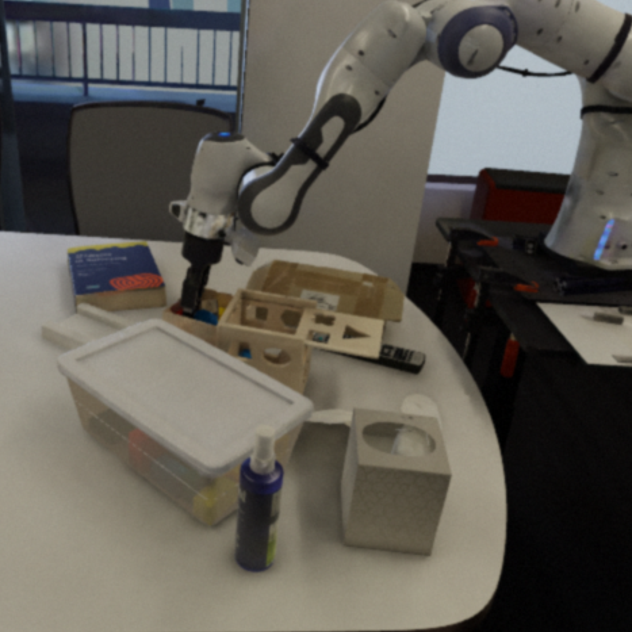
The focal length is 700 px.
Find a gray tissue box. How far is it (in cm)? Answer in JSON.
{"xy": [410, 485], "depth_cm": 83.7}
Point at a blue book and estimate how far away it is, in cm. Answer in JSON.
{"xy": [103, 287], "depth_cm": 141.2}
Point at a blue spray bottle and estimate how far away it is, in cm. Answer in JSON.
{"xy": [259, 517], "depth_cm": 80.4}
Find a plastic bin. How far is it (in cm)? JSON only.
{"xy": [150, 454], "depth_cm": 93.0}
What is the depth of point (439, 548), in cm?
89.1
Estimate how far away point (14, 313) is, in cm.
139.0
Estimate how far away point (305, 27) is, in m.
2.715
